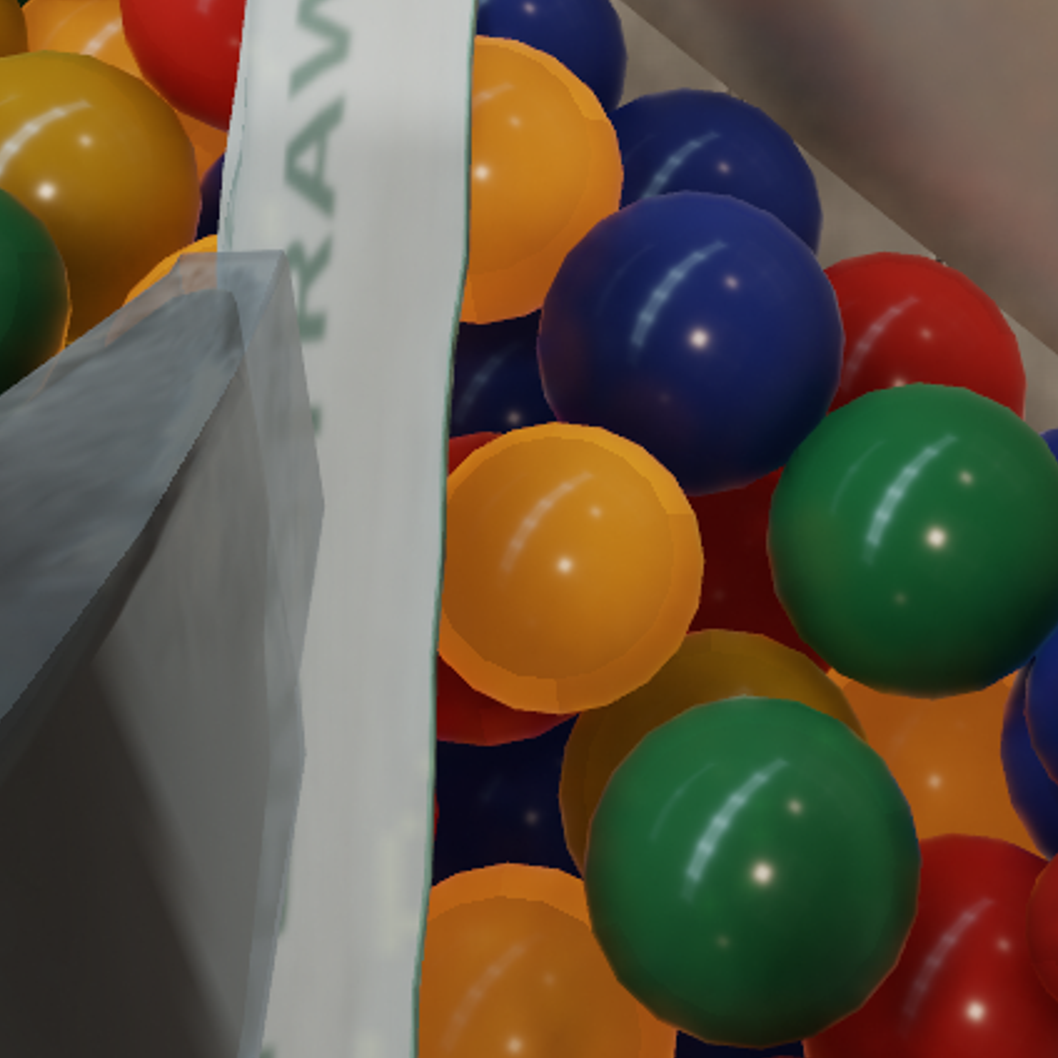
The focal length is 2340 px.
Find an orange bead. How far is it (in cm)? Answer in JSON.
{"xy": [555, 532], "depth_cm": 12.2}
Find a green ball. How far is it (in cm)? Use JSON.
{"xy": [694, 917], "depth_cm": 11.6}
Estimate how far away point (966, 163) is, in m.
0.157
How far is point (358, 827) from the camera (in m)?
0.107
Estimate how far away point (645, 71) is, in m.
0.175
